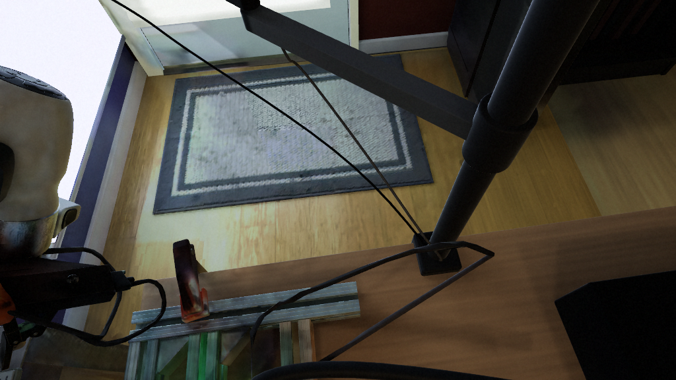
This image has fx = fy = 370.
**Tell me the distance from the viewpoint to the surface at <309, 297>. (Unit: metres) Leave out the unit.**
0.474

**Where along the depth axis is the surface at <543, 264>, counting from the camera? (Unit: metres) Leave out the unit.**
0.514

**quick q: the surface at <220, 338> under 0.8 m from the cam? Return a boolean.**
True

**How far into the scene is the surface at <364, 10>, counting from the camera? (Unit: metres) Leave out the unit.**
1.677

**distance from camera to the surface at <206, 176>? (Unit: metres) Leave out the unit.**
1.551

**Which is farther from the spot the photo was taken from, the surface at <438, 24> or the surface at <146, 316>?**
surface at <438, 24>

